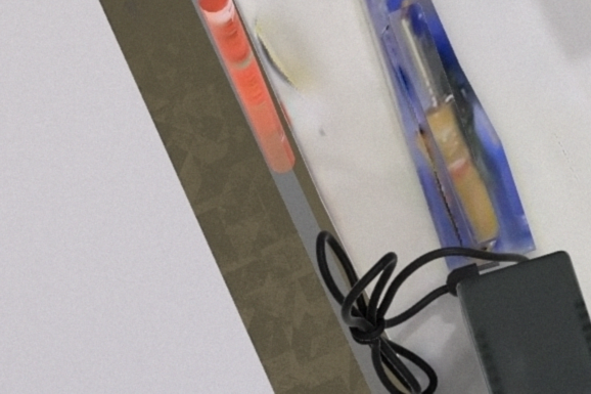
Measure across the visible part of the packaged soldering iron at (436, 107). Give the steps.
Actual size: about 6.7 cm
Edges: (399, 120), (476, 95)
Apparent size = sqrt((476 - 399)^2 + (120 - 95)^2) = 81 px
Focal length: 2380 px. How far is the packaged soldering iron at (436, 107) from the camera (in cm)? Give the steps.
Distance from the camera = focal length * actual size / apparent size = 2380 * 6.7 / 81 = 196.9 cm
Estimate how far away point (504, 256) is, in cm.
185.9
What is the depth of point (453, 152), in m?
1.97
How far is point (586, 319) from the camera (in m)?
1.81
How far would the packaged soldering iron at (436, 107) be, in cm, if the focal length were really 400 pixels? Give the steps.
Distance from the camera = focal length * actual size / apparent size = 400 * 6.7 / 81 = 33.1 cm
